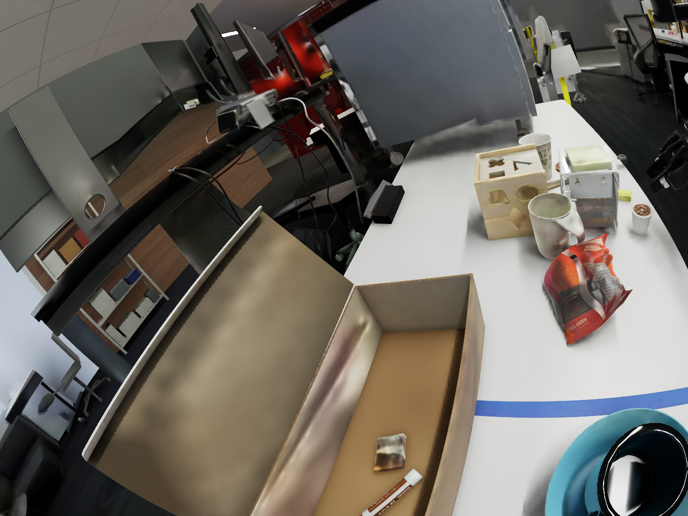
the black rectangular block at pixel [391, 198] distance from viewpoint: 90.1 cm
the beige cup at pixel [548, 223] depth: 41.4 cm
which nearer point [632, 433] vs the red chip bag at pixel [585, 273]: point [632, 433]
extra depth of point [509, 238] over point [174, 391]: 29.3 cm
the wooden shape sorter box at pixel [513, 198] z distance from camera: 50.4 cm
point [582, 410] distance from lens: 26.2 cm
